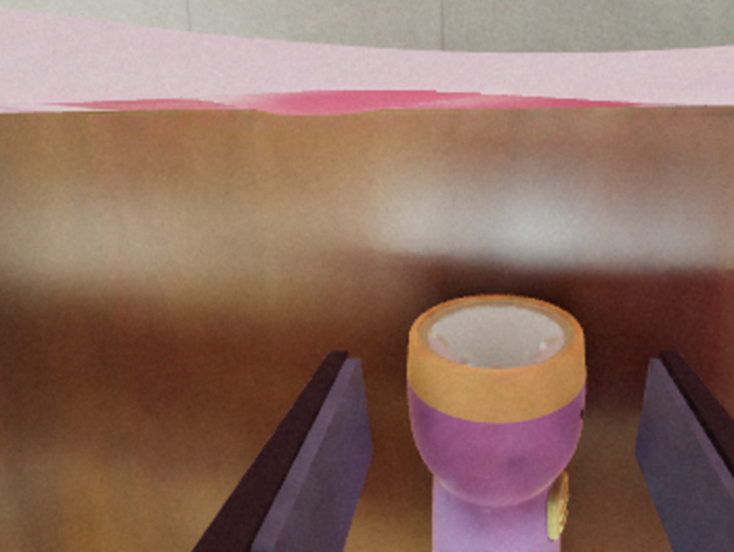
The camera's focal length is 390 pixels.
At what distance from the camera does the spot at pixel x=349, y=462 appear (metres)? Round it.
about 0.09 metres
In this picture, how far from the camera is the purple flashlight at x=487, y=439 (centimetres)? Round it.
about 8 centimetres
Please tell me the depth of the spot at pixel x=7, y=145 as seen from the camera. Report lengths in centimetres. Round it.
about 18 centimetres
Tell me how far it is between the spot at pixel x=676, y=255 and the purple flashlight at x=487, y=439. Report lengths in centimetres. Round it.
about 7 centimetres
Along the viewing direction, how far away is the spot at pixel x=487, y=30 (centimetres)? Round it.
about 71 centimetres
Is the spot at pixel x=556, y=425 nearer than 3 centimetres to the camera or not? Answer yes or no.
no
